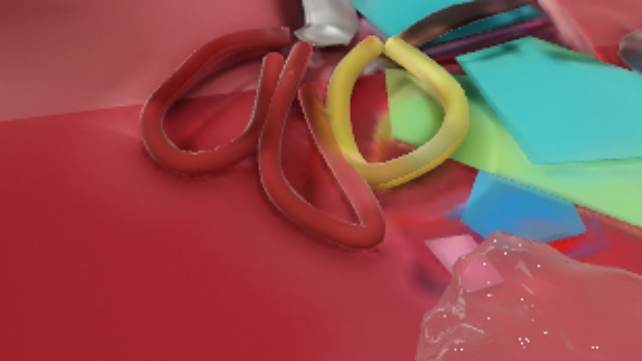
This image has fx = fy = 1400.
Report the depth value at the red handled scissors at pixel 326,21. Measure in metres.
Approximately 0.620 metres
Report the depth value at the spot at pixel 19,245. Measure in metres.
Approximately 0.500 metres
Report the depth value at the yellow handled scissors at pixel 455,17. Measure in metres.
Approximately 0.601 metres
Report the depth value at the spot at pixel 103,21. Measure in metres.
Approximately 0.633 metres
